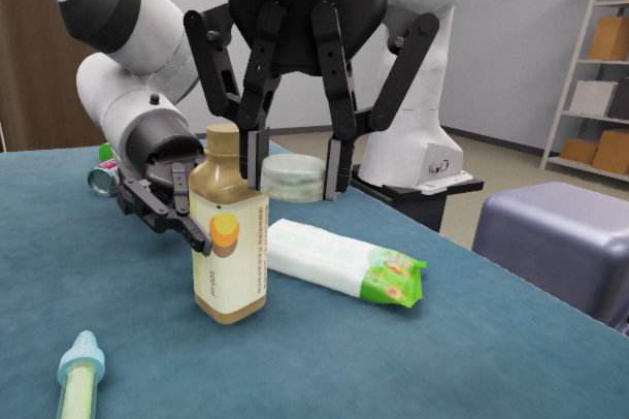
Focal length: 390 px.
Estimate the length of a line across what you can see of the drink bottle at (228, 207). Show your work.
Physical size ≈ 18.2 cm
Edge pixels: (224, 123), (235, 321)
Size in pixels = √((235 − 224)² + (321 − 123)²) = 198 px
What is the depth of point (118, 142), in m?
0.422
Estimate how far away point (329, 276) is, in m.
0.416
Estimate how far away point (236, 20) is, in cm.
21.0
